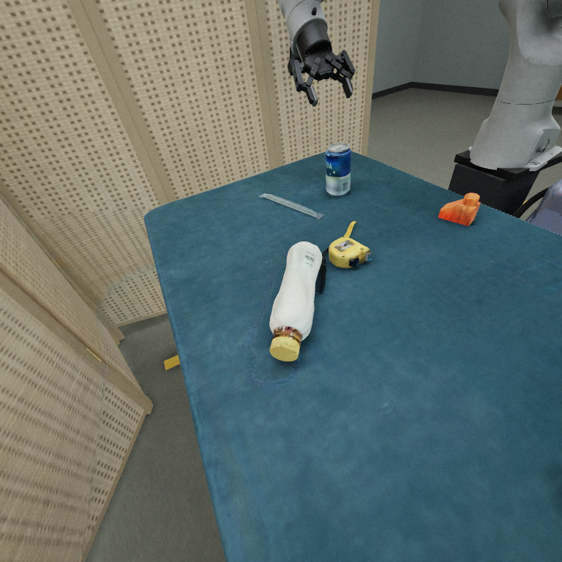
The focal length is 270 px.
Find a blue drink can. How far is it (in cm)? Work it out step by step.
Location: (342, 151)
Edges: (325, 169), (350, 169)
Span in the image = 350 - 325 = 25 px
Physical span: about 6.1 cm
Distance from the camera = focal length * physical span / span in the image = 270 * 6.1 / 25 = 65.9 cm
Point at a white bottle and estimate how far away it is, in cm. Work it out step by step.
Location: (298, 279)
Edges: (280, 288), (314, 296)
Span in the image = sqrt((314 - 280)^2 + (296 - 288)^2) = 35 px
Physical span: about 5.5 cm
Distance from the camera = focal length * physical span / span in the image = 270 * 5.5 / 35 = 42.4 cm
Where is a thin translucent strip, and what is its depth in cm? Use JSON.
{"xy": [304, 209], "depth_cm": 68.4}
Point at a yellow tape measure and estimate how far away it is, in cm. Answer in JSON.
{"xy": [345, 257], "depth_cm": 50.6}
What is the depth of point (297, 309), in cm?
38.9
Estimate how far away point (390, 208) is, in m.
0.657
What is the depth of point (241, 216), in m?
0.721
